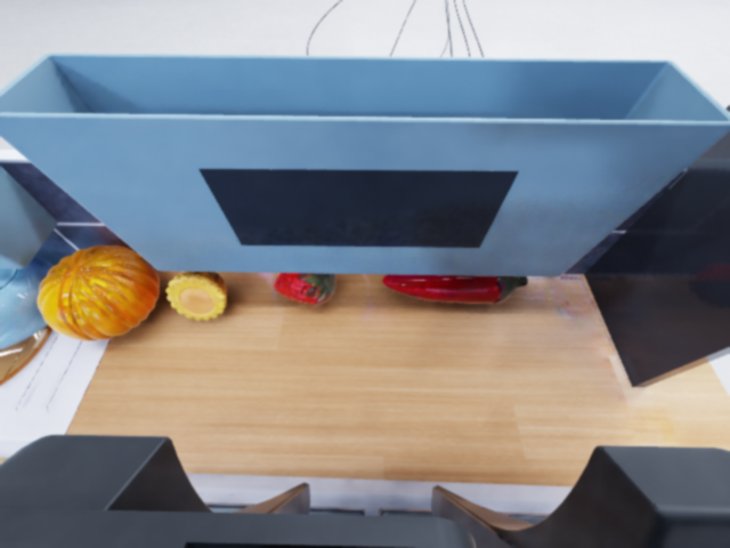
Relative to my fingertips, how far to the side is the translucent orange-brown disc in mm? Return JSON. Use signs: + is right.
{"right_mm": -224}

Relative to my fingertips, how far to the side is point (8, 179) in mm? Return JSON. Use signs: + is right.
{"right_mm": -200}

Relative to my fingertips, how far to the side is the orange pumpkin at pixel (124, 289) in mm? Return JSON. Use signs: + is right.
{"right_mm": -152}

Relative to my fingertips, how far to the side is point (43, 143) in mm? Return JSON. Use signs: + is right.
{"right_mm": -116}

